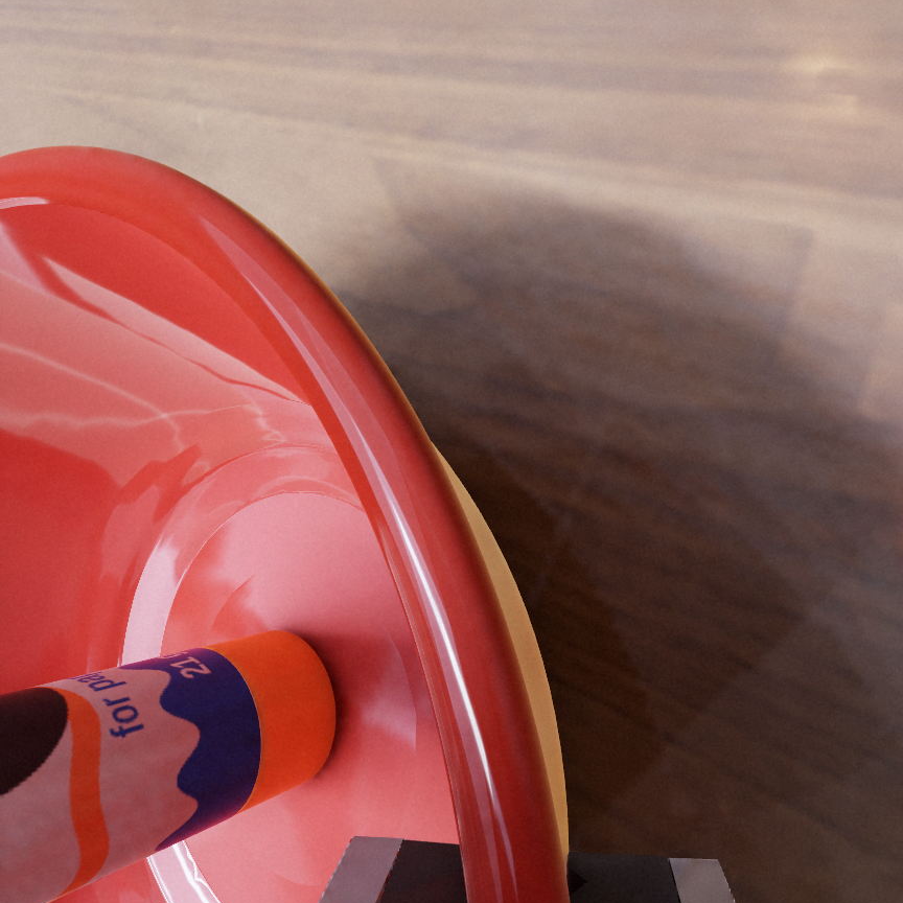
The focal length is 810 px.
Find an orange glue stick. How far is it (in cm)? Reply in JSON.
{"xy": [214, 716], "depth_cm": 11.4}
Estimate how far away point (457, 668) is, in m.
0.058
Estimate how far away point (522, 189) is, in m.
0.145
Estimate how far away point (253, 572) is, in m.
0.147
